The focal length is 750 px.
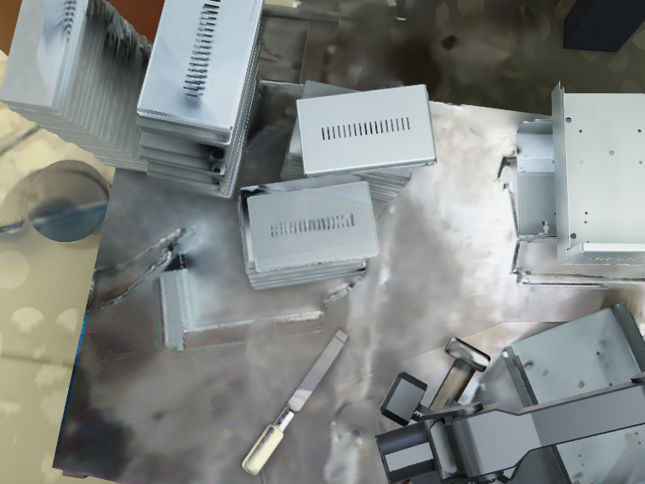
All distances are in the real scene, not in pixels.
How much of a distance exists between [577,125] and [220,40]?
556 millimetres

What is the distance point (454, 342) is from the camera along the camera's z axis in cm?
107.2

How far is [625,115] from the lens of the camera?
3.585 ft

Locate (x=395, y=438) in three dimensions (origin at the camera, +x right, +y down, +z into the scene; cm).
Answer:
(8.3, 22.1, 84.7)

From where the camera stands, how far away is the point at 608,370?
3.574ft

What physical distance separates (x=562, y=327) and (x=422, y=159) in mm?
345

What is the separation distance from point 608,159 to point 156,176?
639mm

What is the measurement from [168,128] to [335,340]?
16.63 inches

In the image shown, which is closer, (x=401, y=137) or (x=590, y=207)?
(x=401, y=137)

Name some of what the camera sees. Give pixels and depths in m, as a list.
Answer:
- hammer [456, 374]: 1.070 m
- grey vented panel [398, 151]: 0.979 m
- file [336, 344]: 1.103 m

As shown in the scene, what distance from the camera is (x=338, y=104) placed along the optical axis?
0.993m

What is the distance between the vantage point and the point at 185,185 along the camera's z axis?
1.007 meters

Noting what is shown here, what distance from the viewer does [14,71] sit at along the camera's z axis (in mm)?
867

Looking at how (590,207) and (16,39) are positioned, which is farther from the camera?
(590,207)

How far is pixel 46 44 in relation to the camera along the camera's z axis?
872 millimetres

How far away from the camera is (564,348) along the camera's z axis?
1.097 m

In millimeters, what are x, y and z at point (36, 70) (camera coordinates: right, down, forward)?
(-330, -198, 867)

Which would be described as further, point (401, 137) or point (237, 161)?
point (237, 161)
